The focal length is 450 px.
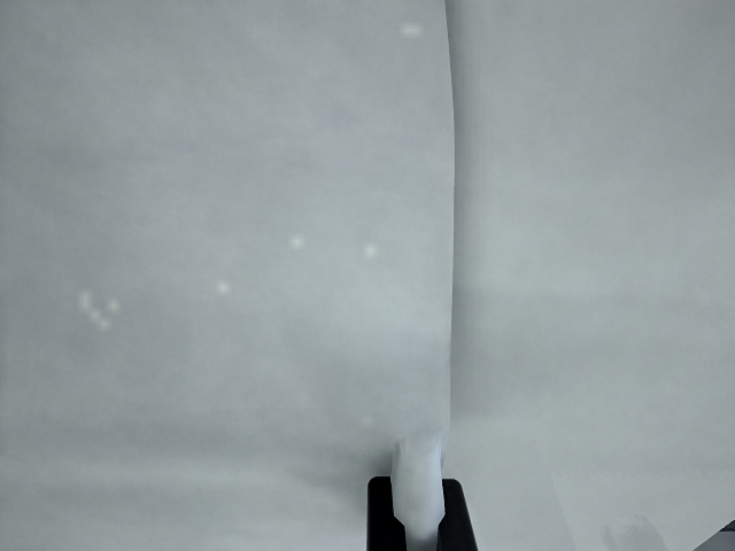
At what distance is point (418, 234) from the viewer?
70 millimetres

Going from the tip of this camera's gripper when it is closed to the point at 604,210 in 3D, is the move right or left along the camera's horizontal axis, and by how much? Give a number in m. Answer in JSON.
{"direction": "right", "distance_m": 0.033}

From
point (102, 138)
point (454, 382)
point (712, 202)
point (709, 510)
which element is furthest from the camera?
point (709, 510)

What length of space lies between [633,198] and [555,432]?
0.243 feet

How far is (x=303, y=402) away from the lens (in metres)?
0.088

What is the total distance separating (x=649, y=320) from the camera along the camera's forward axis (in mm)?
101

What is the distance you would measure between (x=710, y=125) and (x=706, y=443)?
110 mm

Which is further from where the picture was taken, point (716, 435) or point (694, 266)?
point (716, 435)

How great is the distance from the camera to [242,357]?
0.275ft

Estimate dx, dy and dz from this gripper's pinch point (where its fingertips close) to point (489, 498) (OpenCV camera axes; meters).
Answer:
(0.031, 0.022, 0.050)

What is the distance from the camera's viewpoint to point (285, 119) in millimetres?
59

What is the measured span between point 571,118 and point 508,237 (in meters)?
0.022

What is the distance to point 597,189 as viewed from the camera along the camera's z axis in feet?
0.259

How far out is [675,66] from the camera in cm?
6.7

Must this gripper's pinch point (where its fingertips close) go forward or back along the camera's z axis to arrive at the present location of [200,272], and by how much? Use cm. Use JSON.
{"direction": "back", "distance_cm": 2.4}

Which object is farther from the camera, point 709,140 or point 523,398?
point 523,398

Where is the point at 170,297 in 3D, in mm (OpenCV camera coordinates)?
(-34, 4, 77)

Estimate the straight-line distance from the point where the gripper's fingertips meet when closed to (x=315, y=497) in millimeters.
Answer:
25

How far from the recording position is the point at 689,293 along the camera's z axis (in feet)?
0.318

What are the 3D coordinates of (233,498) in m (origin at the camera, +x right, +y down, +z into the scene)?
(-0.034, 0.057, 0.115)

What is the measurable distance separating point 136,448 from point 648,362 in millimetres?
122

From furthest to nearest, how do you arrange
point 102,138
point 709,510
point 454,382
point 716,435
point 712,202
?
point 709,510
point 716,435
point 454,382
point 712,202
point 102,138

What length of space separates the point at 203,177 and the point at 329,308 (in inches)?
1.12

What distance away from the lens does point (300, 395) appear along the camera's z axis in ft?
0.285

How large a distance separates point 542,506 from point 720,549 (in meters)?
0.152

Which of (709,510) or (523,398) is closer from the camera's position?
(523,398)

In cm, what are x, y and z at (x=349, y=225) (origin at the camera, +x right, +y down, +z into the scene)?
(-0.3, -0.8, 6.9)
